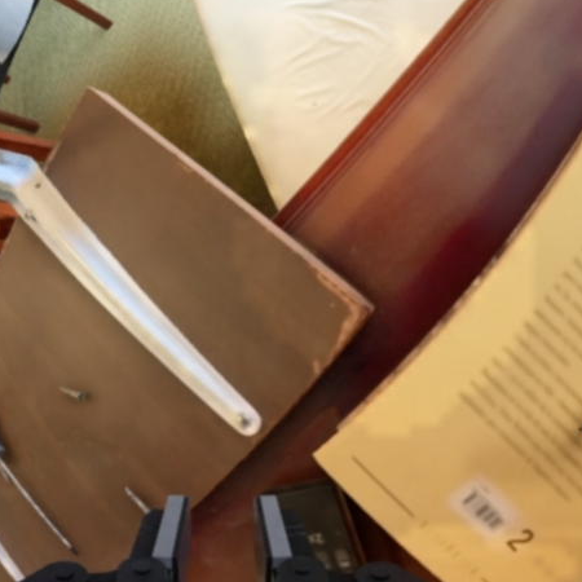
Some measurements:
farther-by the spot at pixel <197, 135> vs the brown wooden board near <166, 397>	0.890 metres
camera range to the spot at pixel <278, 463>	0.258 metres
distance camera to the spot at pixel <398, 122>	0.224 metres
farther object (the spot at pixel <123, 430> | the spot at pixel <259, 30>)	The spot at pixel <259, 30>
